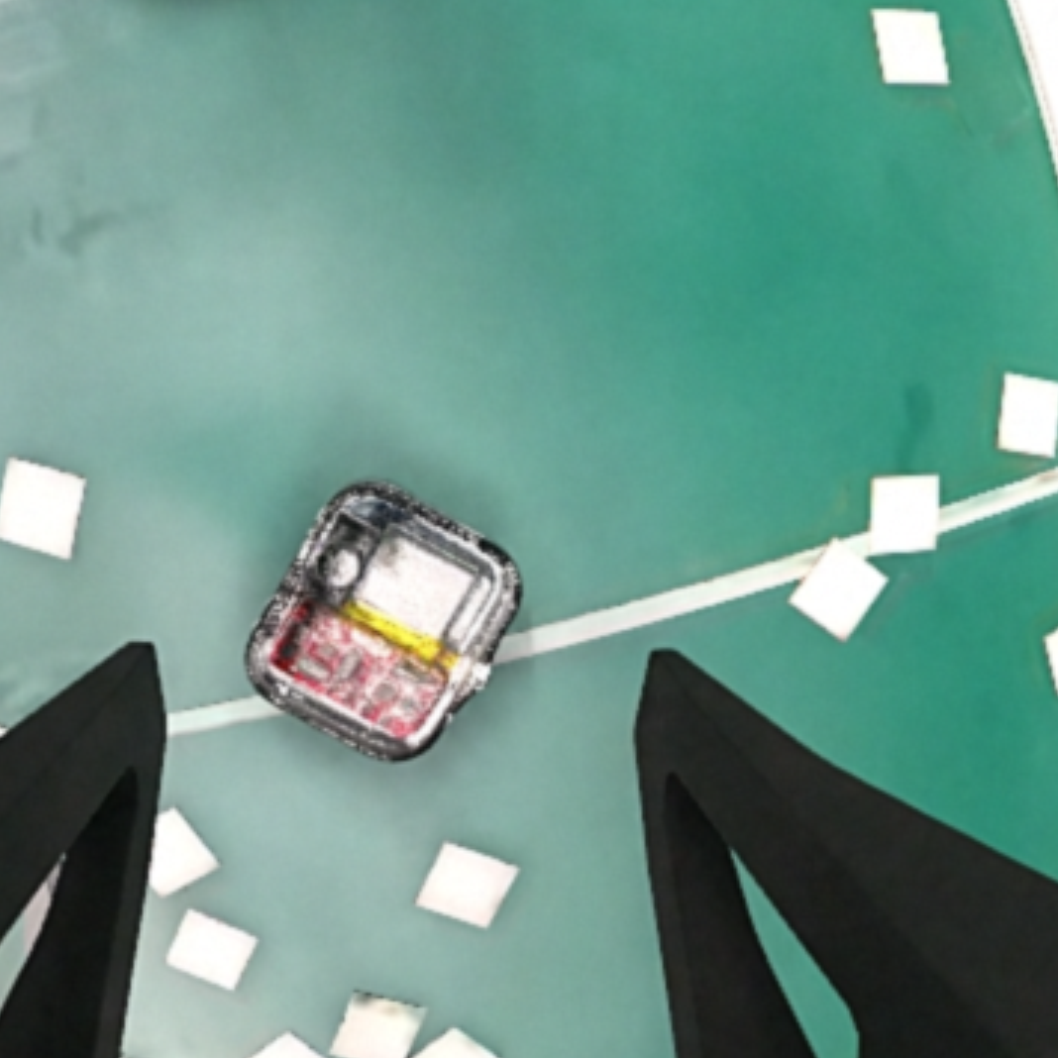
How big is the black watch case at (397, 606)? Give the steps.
Real size ~ 4.5 cm
Opposite edges: (325, 733), (451, 514)
Size in pixels = sqrt((451 - 325)**2 + (733 - 514)**2) = 253 px
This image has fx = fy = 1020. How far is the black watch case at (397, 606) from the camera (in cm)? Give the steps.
Depth = focal length * real size / size in pixels = 1020 * 4.5 / 253 = 18.1 cm
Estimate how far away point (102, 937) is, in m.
0.090
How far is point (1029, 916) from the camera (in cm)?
5.2
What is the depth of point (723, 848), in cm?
9.9
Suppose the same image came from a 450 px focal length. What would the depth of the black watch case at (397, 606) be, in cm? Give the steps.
Depth = focal length * real size / size in pixels = 450 * 4.5 / 253 = 8.0 cm
